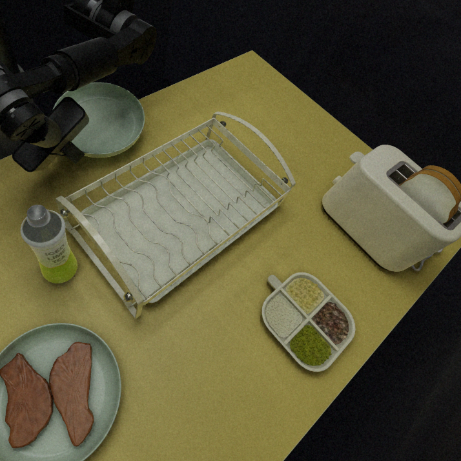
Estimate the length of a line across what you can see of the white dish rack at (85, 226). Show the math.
Physical size ~ 24.6 cm
Edges: (145, 154), (217, 249)
Size in pixels = sqrt((217 - 145)**2 + (249 - 154)**2) = 119 px
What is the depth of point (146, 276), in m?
0.642
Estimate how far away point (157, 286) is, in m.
0.636
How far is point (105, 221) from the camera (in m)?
0.687
